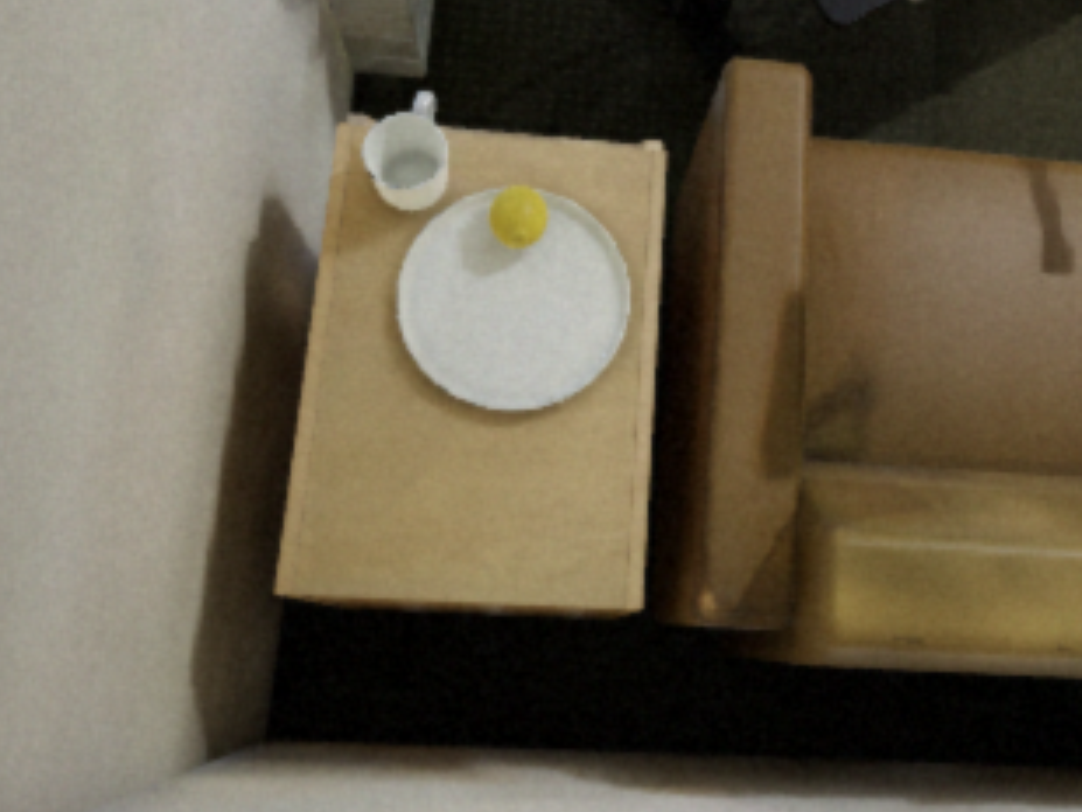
<question>Before the grasp: does the white mug at x=411, y=169 fit within a 4 centimetres grip aperture? Write 1 for yes and 0 for no.</question>
<answer>0</answer>
<question>How far off is the white plate at x=551, y=341 from whoever took this picture? No need to be exact.</question>
<answer>~149 centimetres</answer>
<question>If I drew a straight line from the white plate at x=551, y=341 to the white mug at x=411, y=169, how long would it be? No need to be exact.</question>
<answer>~27 centimetres</answer>
<question>Depth estimate for the white mug at x=411, y=169, please. No need to be exact.</question>
<answer>~153 centimetres</answer>
